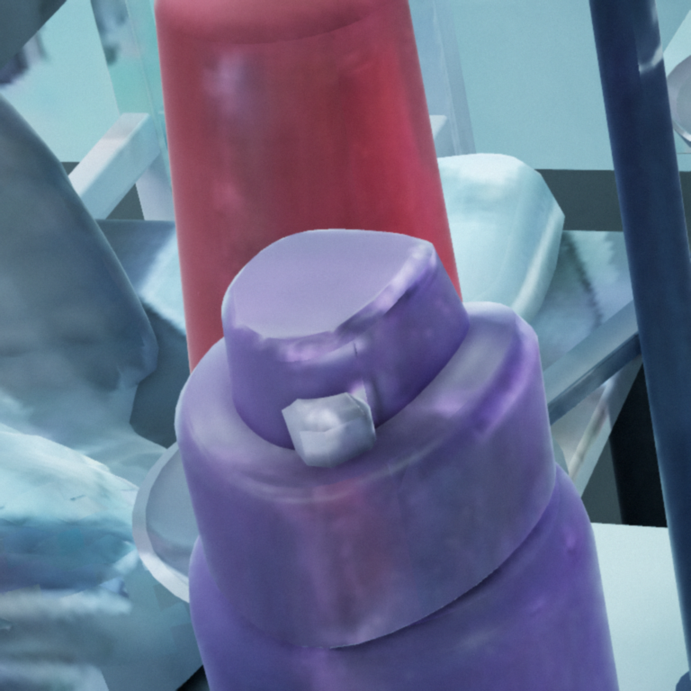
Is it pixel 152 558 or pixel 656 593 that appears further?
pixel 656 593

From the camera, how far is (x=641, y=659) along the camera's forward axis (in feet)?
2.917

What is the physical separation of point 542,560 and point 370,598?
0.044 meters

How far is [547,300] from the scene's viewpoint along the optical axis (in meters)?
1.342

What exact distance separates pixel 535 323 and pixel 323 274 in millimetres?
782

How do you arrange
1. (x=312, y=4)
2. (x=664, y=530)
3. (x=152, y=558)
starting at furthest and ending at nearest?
(x=664, y=530)
(x=152, y=558)
(x=312, y=4)

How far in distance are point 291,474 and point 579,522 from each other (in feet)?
0.257

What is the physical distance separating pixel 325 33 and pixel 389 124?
3.3cm

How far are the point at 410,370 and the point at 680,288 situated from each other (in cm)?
24.1

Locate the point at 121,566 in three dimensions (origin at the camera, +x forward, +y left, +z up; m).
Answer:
(1.127, 0.095, -0.094)

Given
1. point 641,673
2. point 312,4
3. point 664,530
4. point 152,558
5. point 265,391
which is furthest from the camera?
point 664,530

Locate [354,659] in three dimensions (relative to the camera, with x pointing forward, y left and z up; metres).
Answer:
(0.556, -0.002, -0.066)

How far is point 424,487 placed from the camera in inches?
21.16

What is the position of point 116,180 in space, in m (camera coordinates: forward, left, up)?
(2.469, 0.213, 0.153)

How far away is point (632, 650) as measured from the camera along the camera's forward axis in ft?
2.932

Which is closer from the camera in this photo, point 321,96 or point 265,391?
point 265,391

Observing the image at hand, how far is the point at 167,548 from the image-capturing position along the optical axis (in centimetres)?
75.1

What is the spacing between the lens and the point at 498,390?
0.550 metres

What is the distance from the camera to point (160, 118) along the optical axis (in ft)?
8.301

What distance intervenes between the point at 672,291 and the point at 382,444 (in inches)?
9.79

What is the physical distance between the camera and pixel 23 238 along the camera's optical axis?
1390mm

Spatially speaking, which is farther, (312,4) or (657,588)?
(657,588)

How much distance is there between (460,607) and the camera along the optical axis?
0.556m
